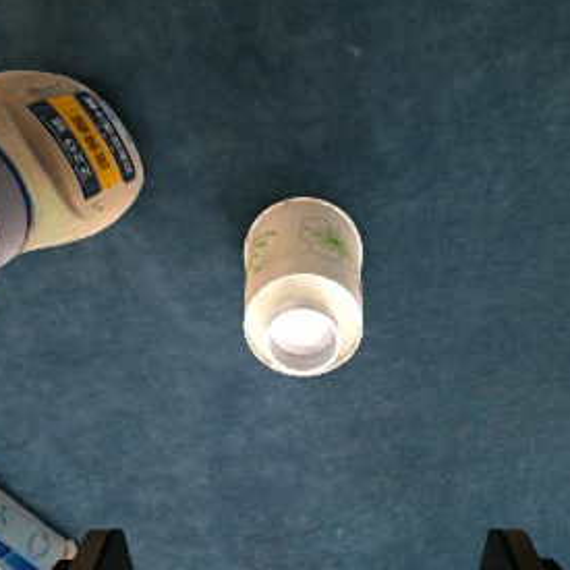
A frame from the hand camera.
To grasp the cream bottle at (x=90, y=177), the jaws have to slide left.
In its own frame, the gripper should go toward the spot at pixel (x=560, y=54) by 13.2 centimetres to the right and 11.1 centimetres up.
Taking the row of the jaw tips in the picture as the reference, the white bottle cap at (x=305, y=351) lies above it.
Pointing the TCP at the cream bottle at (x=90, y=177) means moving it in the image up.
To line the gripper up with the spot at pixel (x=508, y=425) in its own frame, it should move 15.5 centimetres to the right and 14.2 centimetres down.
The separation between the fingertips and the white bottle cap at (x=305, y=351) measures 9.4 centimetres.
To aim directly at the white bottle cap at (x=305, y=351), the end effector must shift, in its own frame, down.
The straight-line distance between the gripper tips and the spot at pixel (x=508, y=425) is 27.6 centimetres.
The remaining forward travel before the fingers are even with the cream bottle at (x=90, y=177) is 11.5 centimetres.
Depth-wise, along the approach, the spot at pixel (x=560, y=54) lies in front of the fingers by 18.0 centimetres.
